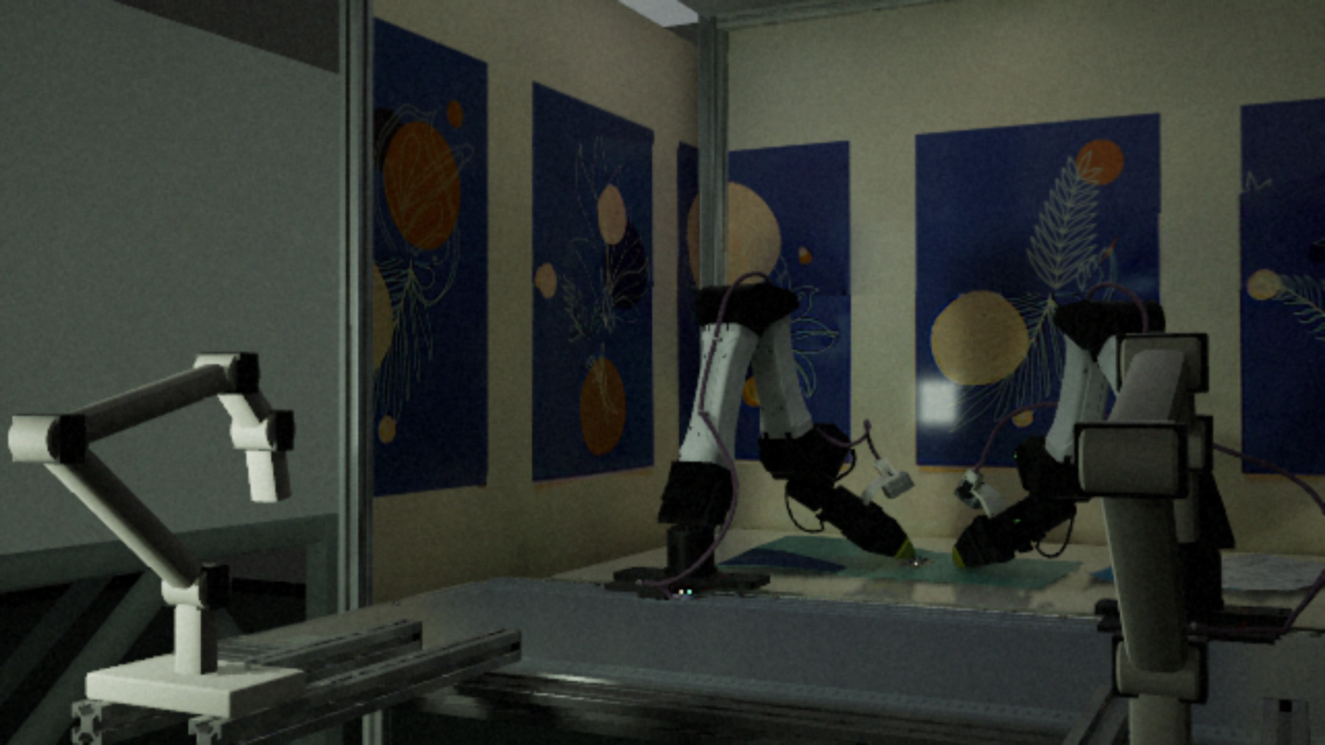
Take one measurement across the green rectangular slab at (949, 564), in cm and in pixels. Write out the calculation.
Real size ≈ 48.8 cm
Edge pixels: (749, 549), (1065, 574)
Apparent size = √((1065 - 749)² + (574 - 549)²) = 317 px
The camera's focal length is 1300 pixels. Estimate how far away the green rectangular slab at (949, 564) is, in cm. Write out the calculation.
Distance from the camera = focal length · real size / apparent size = 1300 · 48.8 / 317 = 200.1 cm
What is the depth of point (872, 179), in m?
2.43
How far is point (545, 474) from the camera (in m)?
2.00
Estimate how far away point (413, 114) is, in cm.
170.2
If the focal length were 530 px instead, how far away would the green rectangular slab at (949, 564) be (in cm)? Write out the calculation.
Distance from the camera = focal length · real size / apparent size = 530 · 48.8 / 317 = 81.6 cm
